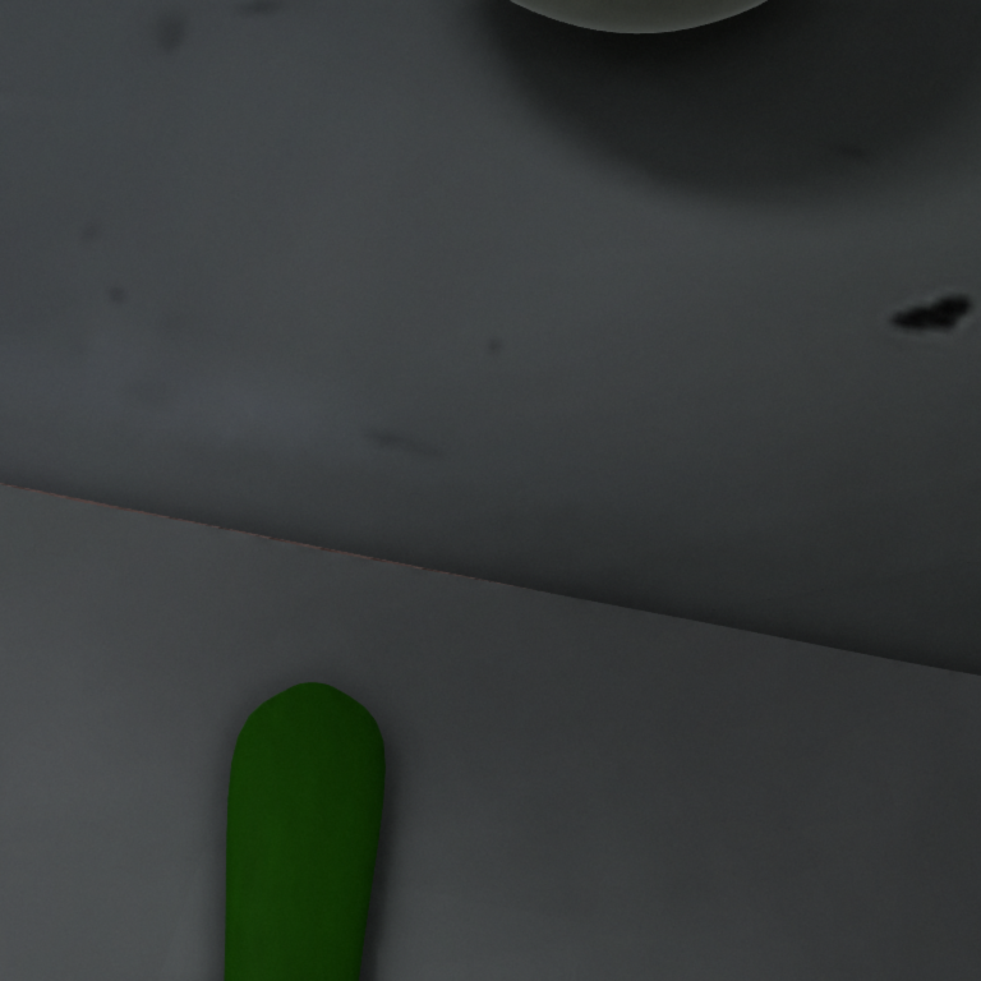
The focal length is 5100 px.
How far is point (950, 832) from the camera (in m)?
0.879
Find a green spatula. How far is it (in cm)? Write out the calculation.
Position in the image: (277, 850)
Edge pixels: (226, 829), (379, 835)
Span in the image = √((379 - 226)² + (835 - 829)²) = 153 px
Actual span ≈ 2.6 cm
Distance = focal length · actual span / span in the image = 5100 · 2.6 / 153 = 86.7 cm
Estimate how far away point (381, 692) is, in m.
0.896
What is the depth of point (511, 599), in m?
0.908
